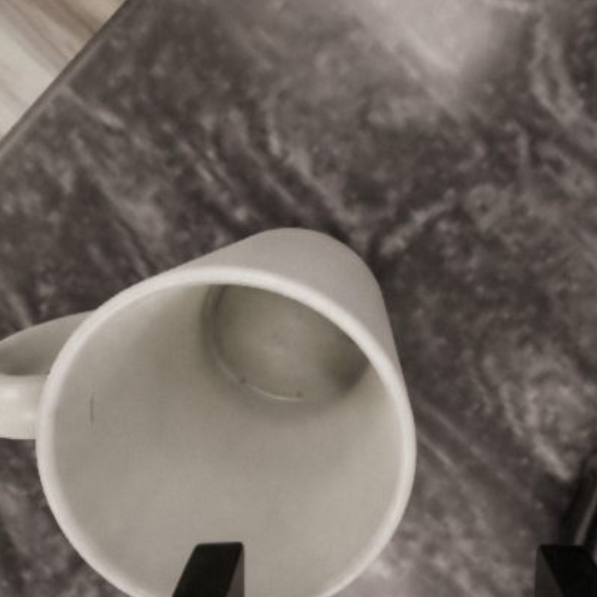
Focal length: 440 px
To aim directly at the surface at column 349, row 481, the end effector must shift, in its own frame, down.
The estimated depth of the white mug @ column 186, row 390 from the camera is 15.4 centimetres.
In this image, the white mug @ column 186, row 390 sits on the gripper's left.
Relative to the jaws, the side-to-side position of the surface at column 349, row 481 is 0.7 centimetres to the left.
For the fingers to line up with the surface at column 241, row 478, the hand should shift 4.2 centimetres to the left.
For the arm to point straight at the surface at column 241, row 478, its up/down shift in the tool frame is 2.8 centimetres down.
